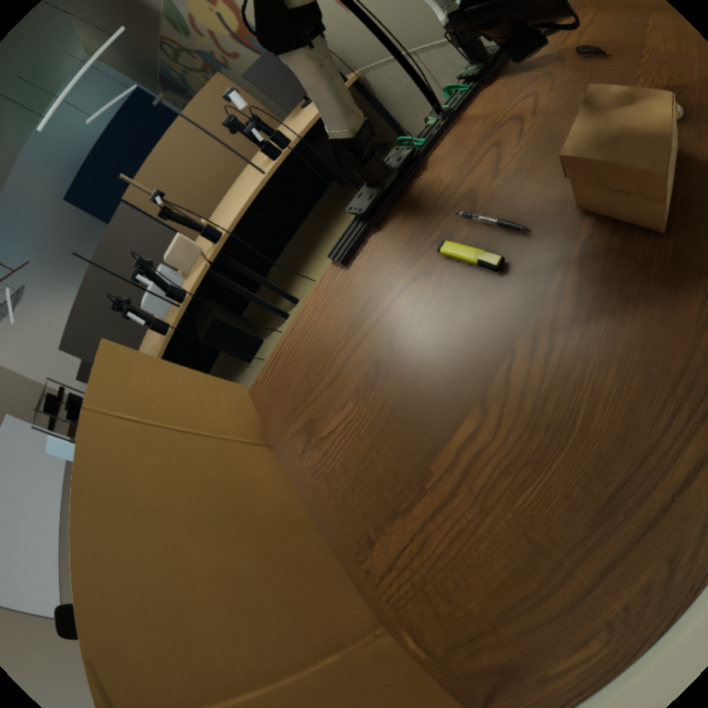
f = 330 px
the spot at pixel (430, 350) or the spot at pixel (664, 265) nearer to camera That's the spot at pixel (664, 265).
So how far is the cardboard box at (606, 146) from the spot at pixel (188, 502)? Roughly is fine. Somewhere around 0.67 m.
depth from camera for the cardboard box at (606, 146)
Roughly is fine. About 0.24 m from the camera.
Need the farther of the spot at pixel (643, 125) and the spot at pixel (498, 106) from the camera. It would be the spot at pixel (498, 106).
